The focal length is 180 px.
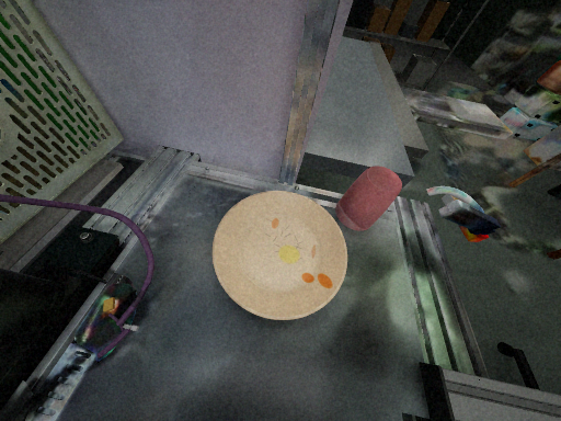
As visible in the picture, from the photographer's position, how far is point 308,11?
0.175 meters

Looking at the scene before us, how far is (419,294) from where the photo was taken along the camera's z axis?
282 mm

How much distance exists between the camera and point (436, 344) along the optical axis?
246mm

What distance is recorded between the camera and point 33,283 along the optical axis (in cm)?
18.5

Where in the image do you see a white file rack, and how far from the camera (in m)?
(44, 37), 0.249 m

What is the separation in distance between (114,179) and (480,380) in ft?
2.027

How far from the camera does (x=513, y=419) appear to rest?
185mm

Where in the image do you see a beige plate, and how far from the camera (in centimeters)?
(284, 270), 27.1 centimeters

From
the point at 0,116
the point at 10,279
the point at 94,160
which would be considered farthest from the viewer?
the point at 94,160

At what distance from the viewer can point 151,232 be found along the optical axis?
0.937ft

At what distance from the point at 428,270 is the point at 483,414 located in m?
0.173

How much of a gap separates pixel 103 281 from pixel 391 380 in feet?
1.208

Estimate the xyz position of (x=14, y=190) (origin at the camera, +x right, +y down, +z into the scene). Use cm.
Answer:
(-37.5, -2.9, 25.4)

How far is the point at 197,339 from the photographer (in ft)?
0.716

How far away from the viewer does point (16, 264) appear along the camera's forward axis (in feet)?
0.796

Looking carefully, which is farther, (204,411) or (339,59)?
(339,59)

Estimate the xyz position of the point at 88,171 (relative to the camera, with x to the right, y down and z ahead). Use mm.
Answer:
(-360, -73, 337)

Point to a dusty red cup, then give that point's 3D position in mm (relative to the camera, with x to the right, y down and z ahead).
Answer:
(353,207), at (122, -5, 300)

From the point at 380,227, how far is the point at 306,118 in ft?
0.787

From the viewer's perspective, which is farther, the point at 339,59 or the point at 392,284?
the point at 339,59
